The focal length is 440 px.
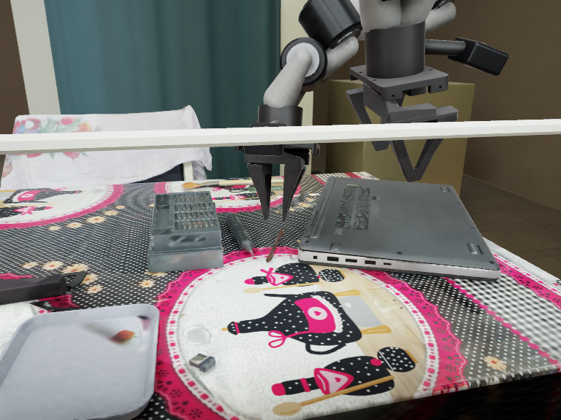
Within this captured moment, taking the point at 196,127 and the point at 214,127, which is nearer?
the point at 196,127

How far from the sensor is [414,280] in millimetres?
515

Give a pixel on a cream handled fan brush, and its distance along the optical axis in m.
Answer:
[192, 185], 0.875 m

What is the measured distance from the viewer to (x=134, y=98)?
6.049 feet

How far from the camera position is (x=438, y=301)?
470 millimetres

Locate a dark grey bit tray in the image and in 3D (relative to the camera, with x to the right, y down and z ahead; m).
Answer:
(199, 233), at (-0.096, 0.028, 0.531)

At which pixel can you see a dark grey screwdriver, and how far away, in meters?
(239, 231), 0.613 meters

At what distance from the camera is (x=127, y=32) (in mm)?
1762

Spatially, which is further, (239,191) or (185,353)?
(239,191)

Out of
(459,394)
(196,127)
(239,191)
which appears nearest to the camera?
(459,394)

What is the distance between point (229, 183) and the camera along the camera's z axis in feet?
2.927

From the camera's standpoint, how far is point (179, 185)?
0.903 meters

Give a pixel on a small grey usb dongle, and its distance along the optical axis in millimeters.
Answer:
(204,365), 357 millimeters

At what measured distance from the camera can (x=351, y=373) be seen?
0.360 meters

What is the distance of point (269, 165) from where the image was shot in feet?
1.942

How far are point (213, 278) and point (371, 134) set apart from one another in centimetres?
33.2

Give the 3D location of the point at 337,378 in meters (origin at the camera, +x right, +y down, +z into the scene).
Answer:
(0.045, 0.134, 0.355)

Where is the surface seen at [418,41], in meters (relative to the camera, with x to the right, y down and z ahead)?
(0.127, -0.155, 0.409)

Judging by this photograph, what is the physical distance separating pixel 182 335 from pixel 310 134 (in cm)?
26.2

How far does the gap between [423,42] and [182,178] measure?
2.472ft

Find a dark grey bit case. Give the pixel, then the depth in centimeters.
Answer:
(207,256), 53.3 centimeters

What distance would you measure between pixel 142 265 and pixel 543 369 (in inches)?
17.07
